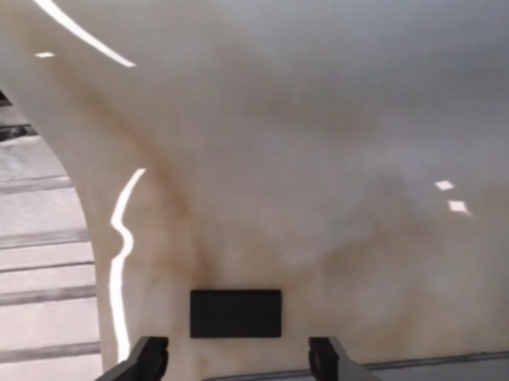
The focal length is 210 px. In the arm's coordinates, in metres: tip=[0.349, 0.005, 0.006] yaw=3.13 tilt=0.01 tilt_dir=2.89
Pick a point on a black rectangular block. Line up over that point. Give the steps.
Black rectangular block: pixel (244, 305)
Going straight down, the gripper lands at: (238, 315)
Gap right in the image: about 0.004 m
Gap up in the image: about 0.007 m
Image right, in the arm's axes = (cos(yaw), sin(yaw)) = (cos(3.13), sin(3.13)) = (-1.000, 0.012)
Image up, in the arm's axes = (-sin(yaw), cos(yaw)) = (-0.012, -1.000)
Move = gap right * image right + gap up * image up = 0.004 * (-1.000, 0.012) + 0.007 * (-0.012, -1.000) = (-0.004, -0.007) m
New position = tip + move = (0.349, 0.005) + (-0.004, -0.007) = (0.345, -0.002) m
Distance to move = sqrt((-0.004)^2 + (-0.007)^2) = 0.008 m
Lined up before moving (within 0.02 m)? 0.008 < 0.02, so yes
